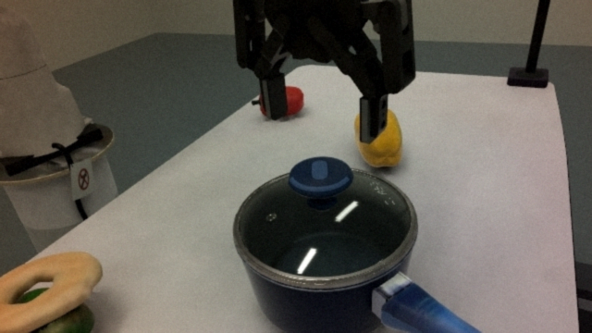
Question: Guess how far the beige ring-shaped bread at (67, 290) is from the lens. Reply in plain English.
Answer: The beige ring-shaped bread at (67, 290) sits 0.371 m from the camera.

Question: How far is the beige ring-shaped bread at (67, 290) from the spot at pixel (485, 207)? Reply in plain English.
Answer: In the real scene, the beige ring-shaped bread at (67, 290) and the spot at pixel (485, 207) are separated by 0.472 m, point to point.

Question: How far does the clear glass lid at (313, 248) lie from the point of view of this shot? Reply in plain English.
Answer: The distance from the camera to the clear glass lid at (313, 248) is 0.338 m.

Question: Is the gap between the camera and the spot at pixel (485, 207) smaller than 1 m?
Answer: Yes

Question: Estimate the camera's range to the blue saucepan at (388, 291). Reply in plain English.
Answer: The scene depth at the blue saucepan at (388, 291) is 0.327 m.

